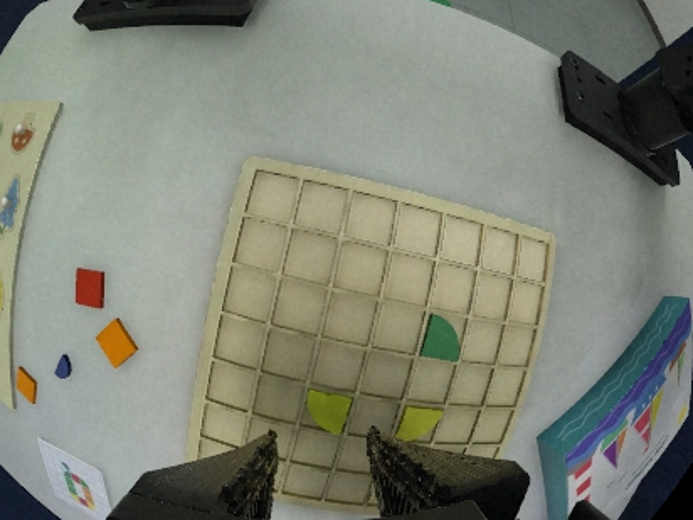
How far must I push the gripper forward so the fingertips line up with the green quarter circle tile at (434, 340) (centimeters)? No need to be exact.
5

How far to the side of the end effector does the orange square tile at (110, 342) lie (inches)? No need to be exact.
6 left

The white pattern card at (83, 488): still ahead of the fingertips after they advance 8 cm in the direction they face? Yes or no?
No.

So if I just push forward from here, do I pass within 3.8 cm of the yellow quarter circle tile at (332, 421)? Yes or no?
Yes.

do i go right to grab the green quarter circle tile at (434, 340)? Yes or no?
Yes.

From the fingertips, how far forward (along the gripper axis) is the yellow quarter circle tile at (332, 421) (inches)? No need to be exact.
2

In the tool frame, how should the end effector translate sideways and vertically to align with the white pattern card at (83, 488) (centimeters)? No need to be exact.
21 left / 14 down

